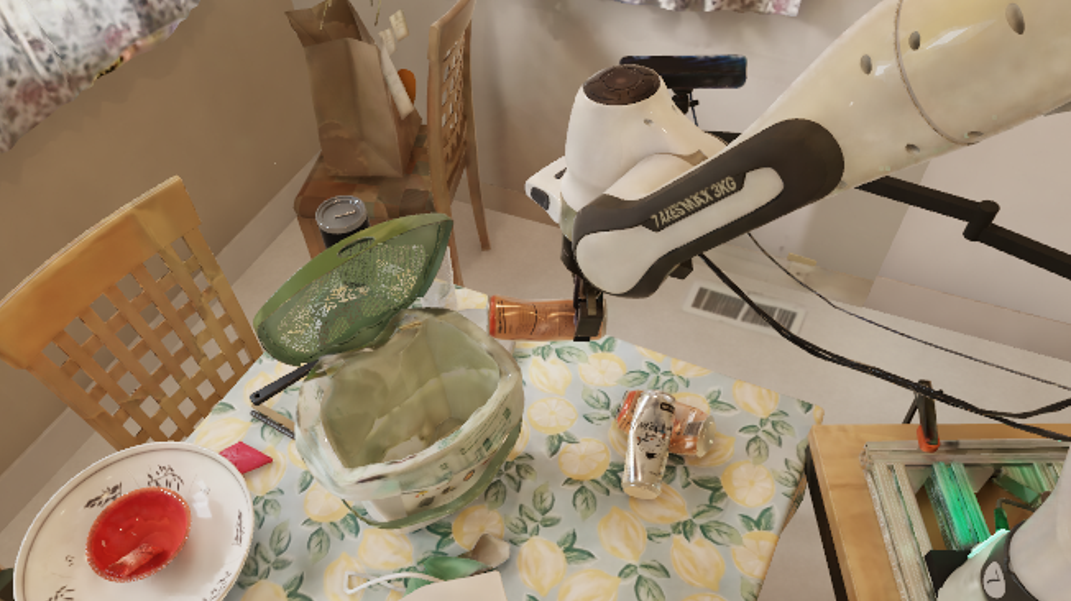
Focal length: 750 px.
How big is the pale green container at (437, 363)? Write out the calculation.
Actual size ≈ 30.3 cm
Edge pixels: (307, 469), (505, 348)
Size in the image = √((505 − 307)² + (469 − 348)²) = 232 px
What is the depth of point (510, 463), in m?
1.16
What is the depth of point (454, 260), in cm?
217.4
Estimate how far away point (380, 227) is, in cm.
85.5
